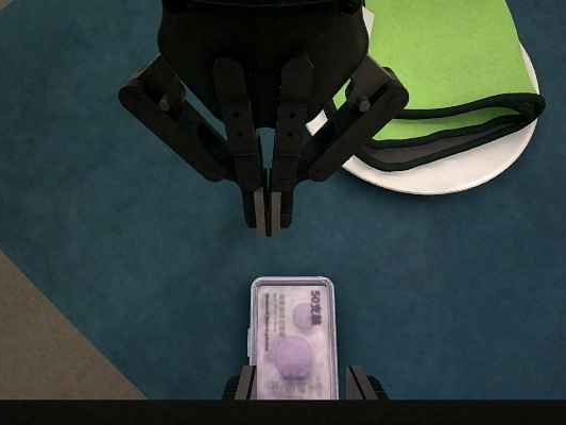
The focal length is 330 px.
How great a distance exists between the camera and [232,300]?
249mm

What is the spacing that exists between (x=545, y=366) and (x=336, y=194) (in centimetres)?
19.5

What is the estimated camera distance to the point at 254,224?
0.198 metres

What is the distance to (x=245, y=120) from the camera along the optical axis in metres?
0.142

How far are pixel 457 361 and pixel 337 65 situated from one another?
0.735 ft

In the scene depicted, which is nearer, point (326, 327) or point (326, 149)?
point (326, 149)

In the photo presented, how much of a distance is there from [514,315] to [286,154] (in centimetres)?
22.2

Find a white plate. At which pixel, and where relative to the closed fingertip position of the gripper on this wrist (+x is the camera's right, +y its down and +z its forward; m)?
[473, 164], offset (0.141, -0.128, 0.093)

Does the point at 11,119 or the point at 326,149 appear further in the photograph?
the point at 11,119

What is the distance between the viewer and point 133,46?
0.306 m

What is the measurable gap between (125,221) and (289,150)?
0.174 m

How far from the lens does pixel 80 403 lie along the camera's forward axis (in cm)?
2.6

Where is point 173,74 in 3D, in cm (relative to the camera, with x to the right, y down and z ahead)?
(-4.7, -5.9, 14.1)

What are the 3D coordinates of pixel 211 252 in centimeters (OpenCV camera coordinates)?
(-5.6, 3.1, 25.8)

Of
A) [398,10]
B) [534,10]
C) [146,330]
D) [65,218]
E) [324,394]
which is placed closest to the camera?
[324,394]

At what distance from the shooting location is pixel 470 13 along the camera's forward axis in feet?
0.892

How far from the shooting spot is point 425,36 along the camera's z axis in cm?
27.8

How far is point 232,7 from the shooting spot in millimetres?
119
